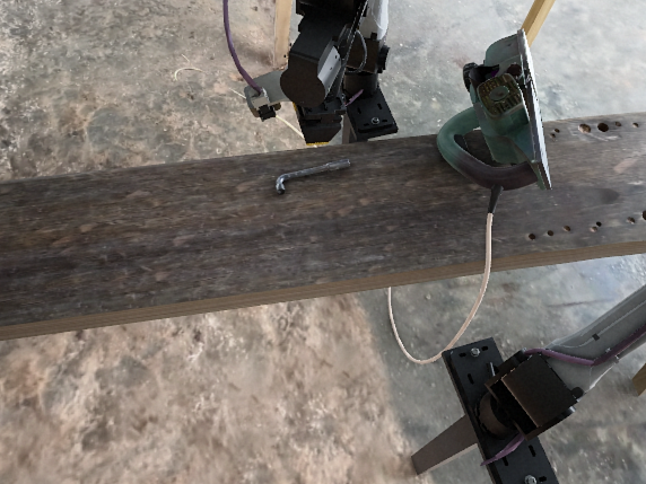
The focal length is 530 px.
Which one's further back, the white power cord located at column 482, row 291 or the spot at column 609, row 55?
spot at column 609, row 55
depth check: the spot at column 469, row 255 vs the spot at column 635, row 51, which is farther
spot at column 635, row 51
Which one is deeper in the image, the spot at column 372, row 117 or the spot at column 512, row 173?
spot at column 372, row 117
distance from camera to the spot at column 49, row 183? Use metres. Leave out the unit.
0.899
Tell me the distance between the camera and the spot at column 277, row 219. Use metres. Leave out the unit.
0.872
